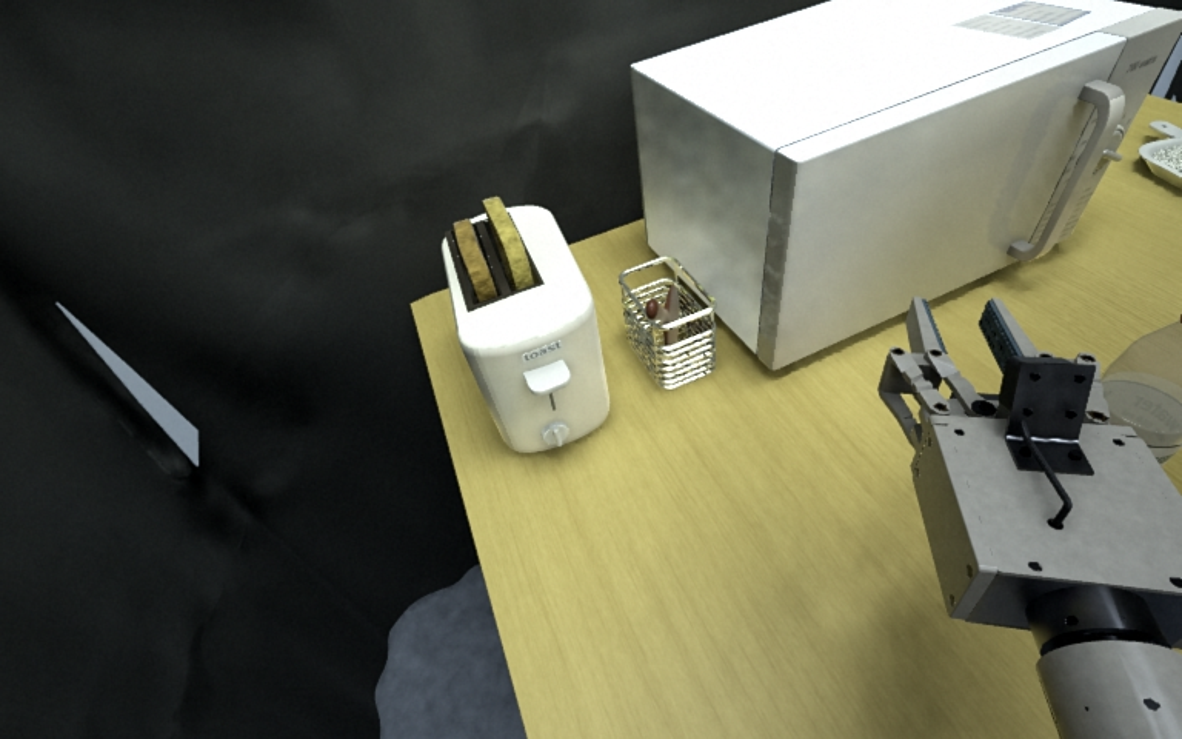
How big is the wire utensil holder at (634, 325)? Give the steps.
Actual span ≈ 14.1 cm
Edges: (649, 262), (694, 380)
Span in pixels = √((694 - 649)² + (380 - 262)²) = 126 px
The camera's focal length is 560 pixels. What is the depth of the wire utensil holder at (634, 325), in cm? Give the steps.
Distance from the camera = focal length · actual span / span in pixels = 560 · 14.1 / 126 = 62.7 cm
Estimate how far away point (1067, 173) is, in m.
0.576
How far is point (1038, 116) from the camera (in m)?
0.501
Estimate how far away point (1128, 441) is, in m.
0.241
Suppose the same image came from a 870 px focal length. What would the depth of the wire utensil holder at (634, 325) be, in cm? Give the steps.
Distance from the camera = focal length · actual span / span in pixels = 870 · 14.1 / 126 = 97.4 cm
